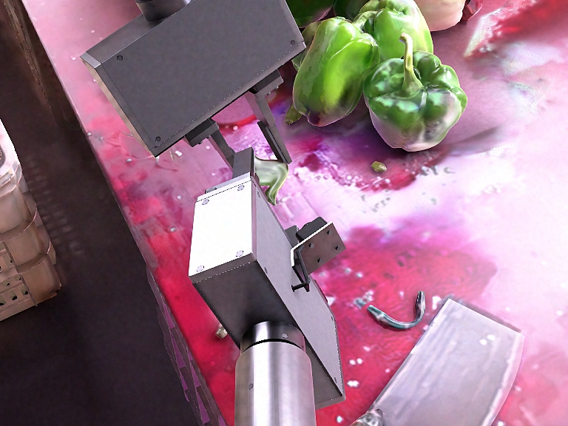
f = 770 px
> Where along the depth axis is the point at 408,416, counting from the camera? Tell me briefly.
About 25.0 inches from the camera.
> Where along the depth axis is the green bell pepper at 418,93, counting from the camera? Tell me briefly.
Roughly 30.3 inches.
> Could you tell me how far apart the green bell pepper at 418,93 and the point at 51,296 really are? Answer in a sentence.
The distance is about 25.3 inches.
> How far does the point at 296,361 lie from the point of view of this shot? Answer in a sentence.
That's 18.4 inches.
